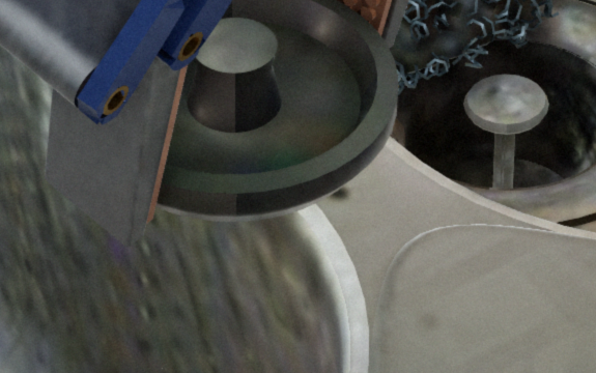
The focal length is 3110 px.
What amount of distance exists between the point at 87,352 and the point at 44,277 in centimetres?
2.3

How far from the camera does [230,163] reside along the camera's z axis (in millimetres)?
580

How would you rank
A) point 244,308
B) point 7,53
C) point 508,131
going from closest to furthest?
point 244,308 < point 7,53 < point 508,131

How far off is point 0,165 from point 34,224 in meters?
0.018

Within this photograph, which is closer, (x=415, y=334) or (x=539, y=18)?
(x=415, y=334)

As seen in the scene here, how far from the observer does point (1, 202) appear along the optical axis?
2.601 feet

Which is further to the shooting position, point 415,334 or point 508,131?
point 508,131

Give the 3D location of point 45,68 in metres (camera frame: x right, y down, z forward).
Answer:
(-0.042, -0.019, 0.512)

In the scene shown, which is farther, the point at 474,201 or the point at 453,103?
the point at 453,103

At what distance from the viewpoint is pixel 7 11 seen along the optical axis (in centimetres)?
51.4

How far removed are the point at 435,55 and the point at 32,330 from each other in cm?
16.8

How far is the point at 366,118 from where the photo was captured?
1.906ft

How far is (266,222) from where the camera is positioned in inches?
26.26

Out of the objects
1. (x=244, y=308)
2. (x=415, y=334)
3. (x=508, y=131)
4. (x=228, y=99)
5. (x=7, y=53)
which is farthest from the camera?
(x=508, y=131)

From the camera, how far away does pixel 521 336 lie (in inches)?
24.41

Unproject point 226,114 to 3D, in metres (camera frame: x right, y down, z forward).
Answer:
(-0.013, -0.014, 0.584)

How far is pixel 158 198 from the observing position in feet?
1.875

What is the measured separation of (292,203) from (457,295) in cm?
6.9

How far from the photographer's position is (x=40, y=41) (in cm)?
51.2

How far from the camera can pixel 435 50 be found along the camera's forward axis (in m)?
0.904

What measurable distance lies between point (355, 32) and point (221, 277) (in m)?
0.113

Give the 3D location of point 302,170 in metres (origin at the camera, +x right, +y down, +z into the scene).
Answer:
(0.001, -0.003, 0.571)

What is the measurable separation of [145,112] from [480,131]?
0.426 meters
